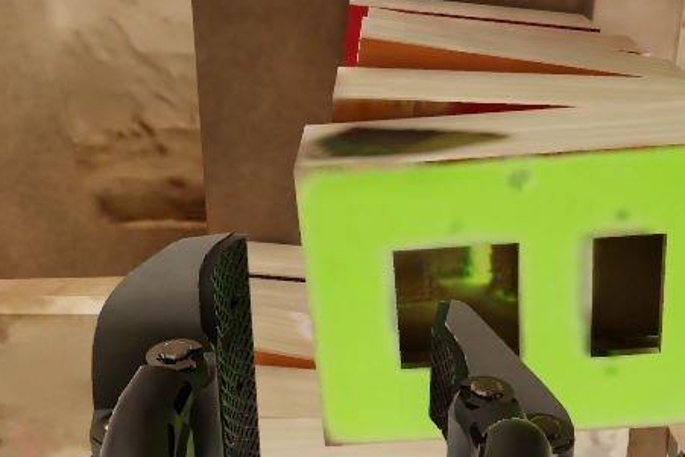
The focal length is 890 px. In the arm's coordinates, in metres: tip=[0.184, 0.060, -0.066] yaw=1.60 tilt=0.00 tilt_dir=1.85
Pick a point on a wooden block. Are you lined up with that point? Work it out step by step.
Wooden block: pixel (421, 44)
Spot straight below the gripper: (350, 261)
Offset right in the picture ≈ 0.021 m
Offset up in the picture ≈ 0.039 m
Picture right, in the arm's axes = (cos(yaw), sin(yaw)) = (cos(1.60), sin(1.60)) = (-0.029, 1.000)
Picture up, in the arm's axes = (-sin(yaw), cos(yaw)) = (-1.000, -0.029)
Move = offset right * picture right + offset up * picture up = 0.021 * (-0.029, 1.000) + 0.039 * (-1.000, -0.029) = (-0.040, 0.020) m
New position = tip + move = (0.184, 0.060) + (-0.040, 0.020) = (0.144, 0.080) m
Length of the move = sqrt((-0.040)^2 + 0.020^2) = 0.045 m
Lined up (within 0.02 m)? 0.045 >= 0.02, so no
